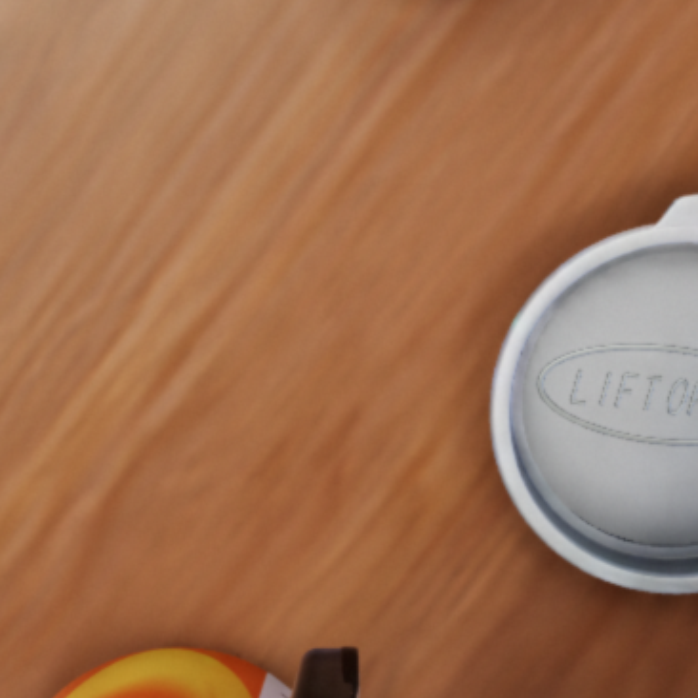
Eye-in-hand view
### Find the real distance, not the image one, between the metal container @ x=689, y=391 and pixel x=693, y=460. Answer in a sentence.
My estimate is 1.3 centimeters.

### How far from the camera would you say the metal container @ x=689, y=391 is? Tell me briefly.
Looks like 22.6 centimeters.

### What depth does the camera see pixel x=452, y=0 at? Tell me briefly.
Around 21.7 centimeters.

### Tell me the distance from the camera to pixel x=693, y=460. Tell me briefly.
Approximately 22.8 centimeters.

### Estimate how far from the lens pixel x=25, y=46 is. Tell me briefly.
Roughly 22.6 centimeters from the viewpoint.

### What distance separates pixel x=281, y=540 from the camera? Answer in a sentence.
Pixel x=281, y=540 sits about 24.1 centimeters away.

